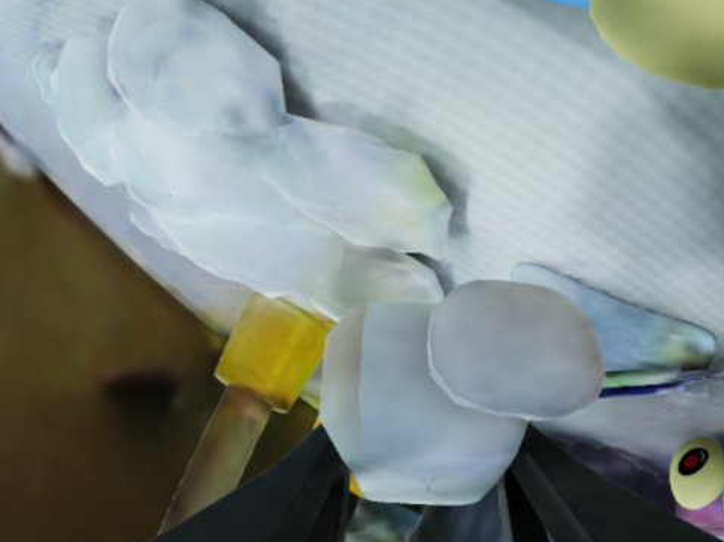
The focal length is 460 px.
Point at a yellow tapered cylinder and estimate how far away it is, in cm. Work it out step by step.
Position in the image: (268, 358)
Edge pixels: (250, 393), (297, 305)
Span in the image = √((297 - 250)² + (393 - 305)²) = 100 px
Real span ≈ 6.4 cm
Distance = focal length × real span / span in the image = 460 × 6.4 / 100 = 29.4 cm
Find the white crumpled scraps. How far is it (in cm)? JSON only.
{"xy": [230, 143], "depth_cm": 14.3}
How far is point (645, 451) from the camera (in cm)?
29.9
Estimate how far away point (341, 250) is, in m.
0.196
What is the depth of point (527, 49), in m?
0.109
